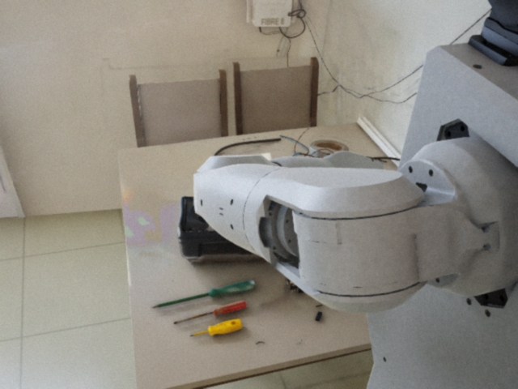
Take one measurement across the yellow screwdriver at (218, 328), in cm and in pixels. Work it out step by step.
Real size ≈ 11.4 cm
Opposite edges: (190, 336), (241, 323)
Size in the image = √((241 - 190)² + (336 - 323)²) = 53 px
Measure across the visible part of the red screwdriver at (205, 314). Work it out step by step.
Real size ≈ 16.8 cm
Opposite edges: (173, 323), (246, 303)
Size in the image = √((246 - 173)² + (323 - 303)²) = 76 px
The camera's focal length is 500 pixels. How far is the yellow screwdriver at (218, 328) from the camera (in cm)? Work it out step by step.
Distance from the camera = focal length · real size / size in the image = 500 · 11.4 / 53 = 107.5 cm
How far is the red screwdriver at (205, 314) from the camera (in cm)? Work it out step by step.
Distance from the camera = focal length · real size / size in the image = 500 · 16.8 / 76 = 110.5 cm
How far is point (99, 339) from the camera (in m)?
1.988
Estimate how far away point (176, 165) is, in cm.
157.6
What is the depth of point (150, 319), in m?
1.118
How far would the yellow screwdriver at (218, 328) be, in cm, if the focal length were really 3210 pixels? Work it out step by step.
Distance from the camera = focal length · real size / size in the image = 3210 · 11.4 / 53 = 690.5 cm
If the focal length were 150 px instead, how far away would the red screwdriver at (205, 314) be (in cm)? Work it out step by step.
Distance from the camera = focal length · real size / size in the image = 150 · 16.8 / 76 = 33.2 cm
